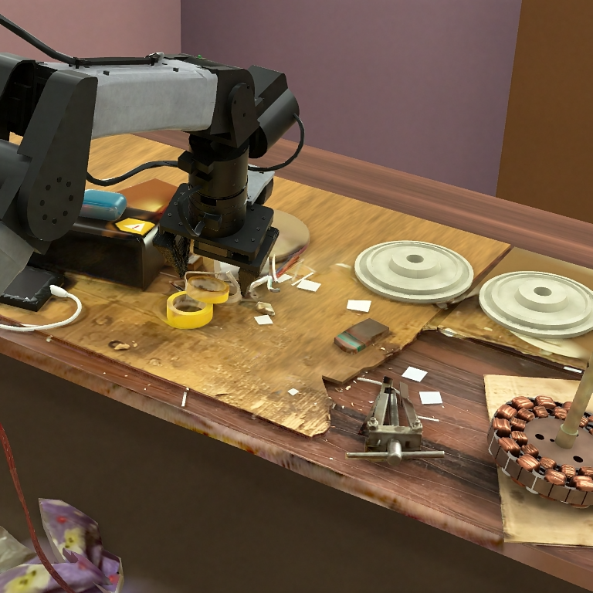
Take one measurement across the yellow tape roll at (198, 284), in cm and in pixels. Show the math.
Actual span ≈ 4.5 cm
Opposite edges: (187, 286), (228, 292)
Span in the image = √((228 - 187)² + (292 - 286)²) = 41 px
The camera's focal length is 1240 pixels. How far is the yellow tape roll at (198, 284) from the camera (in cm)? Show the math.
Distance from the camera = focal length · actual span / span in the image = 1240 · 4.5 / 41 = 136.1 cm
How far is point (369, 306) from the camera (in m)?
1.347
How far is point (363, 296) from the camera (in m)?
1.369
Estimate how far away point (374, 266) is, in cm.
140.8
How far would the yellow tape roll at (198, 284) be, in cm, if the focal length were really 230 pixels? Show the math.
Distance from the camera = focal length · actual span / span in the image = 230 · 4.5 / 41 = 25.2 cm
